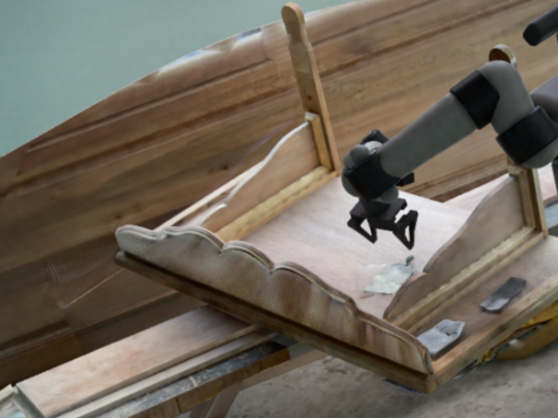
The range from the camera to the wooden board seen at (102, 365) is 3.71 m.
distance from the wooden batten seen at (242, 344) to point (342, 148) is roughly 1.00 m
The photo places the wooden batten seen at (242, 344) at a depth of 3.66 m.
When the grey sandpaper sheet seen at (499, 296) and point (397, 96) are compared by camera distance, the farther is point (397, 96).
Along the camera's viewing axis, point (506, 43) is 4.60 m out.
